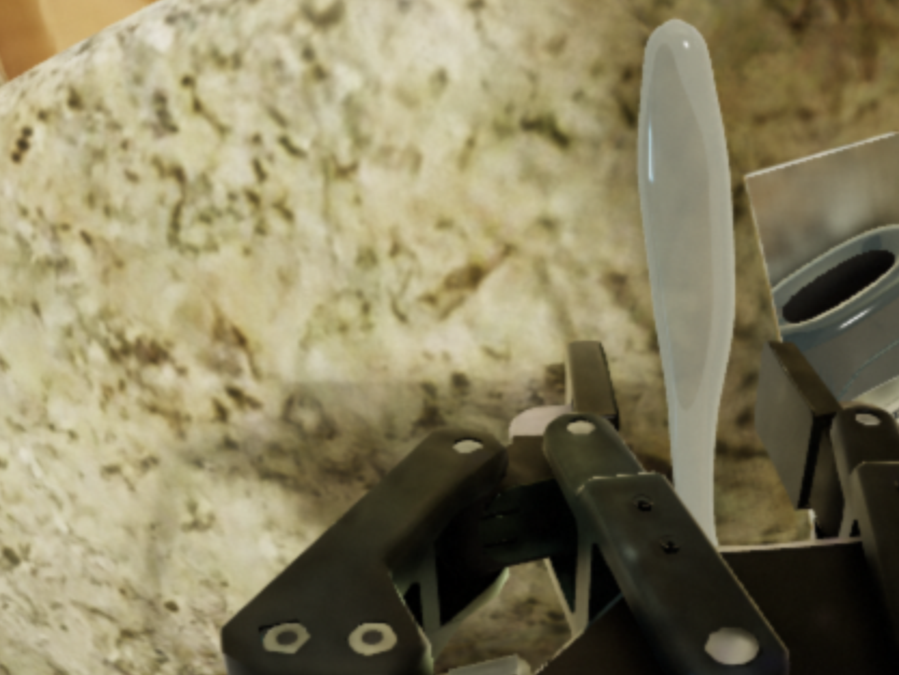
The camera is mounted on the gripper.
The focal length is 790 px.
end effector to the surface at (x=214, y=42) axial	2.7 centimetres
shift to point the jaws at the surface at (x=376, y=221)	Left: 7.2 centimetres / up: 2.9 centimetres
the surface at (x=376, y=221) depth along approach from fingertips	3.1 centimetres
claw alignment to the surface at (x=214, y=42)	Left: 11.0 centimetres / up: 7.7 centimetres
